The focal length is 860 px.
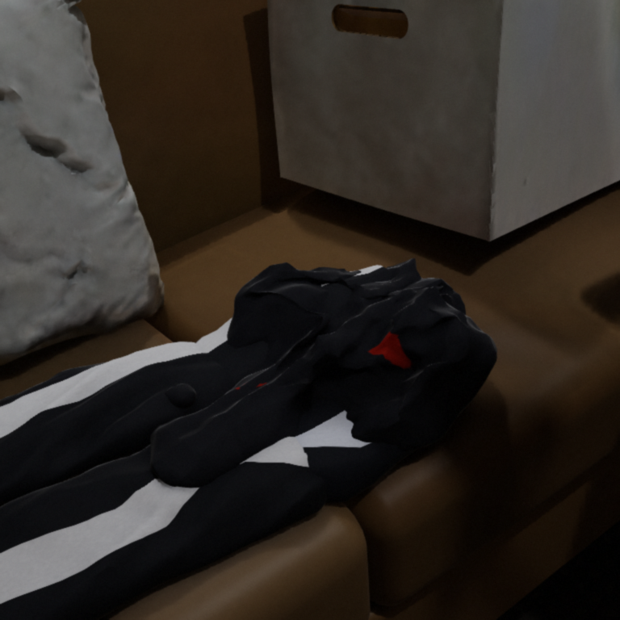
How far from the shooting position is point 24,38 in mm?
726

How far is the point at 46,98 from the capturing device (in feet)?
2.44

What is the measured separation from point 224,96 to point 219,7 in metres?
0.10

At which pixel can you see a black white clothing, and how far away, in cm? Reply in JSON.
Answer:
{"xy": [198, 438], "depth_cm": 66.5}

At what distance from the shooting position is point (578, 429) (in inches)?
31.37

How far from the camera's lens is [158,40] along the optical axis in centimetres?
95.7

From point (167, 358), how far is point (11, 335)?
0.15 metres

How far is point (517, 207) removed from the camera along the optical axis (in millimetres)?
853

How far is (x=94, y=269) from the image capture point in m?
0.82

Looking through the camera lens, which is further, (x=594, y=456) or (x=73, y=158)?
(x=594, y=456)

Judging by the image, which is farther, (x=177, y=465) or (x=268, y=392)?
(x=268, y=392)

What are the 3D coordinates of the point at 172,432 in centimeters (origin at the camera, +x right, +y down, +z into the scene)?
(-10.9, 9.7, 68.0)

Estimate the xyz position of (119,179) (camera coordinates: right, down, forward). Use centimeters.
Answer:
(-18.3, -12.5, 82.3)

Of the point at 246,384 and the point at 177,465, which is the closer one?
the point at 177,465

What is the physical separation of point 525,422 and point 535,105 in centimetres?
30.4

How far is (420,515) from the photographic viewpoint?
0.70 meters

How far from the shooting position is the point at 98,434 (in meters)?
0.71

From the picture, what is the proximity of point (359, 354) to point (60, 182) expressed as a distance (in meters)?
0.32
